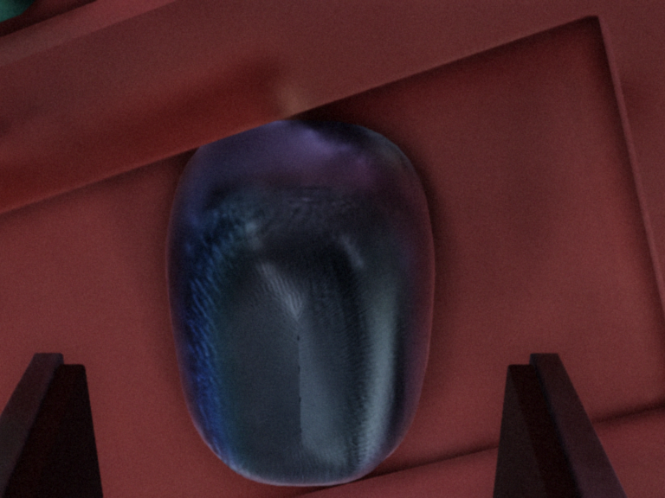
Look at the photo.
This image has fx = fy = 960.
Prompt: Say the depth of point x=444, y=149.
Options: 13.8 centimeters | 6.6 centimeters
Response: 13.8 centimeters

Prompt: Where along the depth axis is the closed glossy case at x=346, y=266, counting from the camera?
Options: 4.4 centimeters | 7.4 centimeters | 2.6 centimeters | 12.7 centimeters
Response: 12.7 centimeters

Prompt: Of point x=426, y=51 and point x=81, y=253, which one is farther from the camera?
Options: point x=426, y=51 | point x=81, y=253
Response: point x=81, y=253

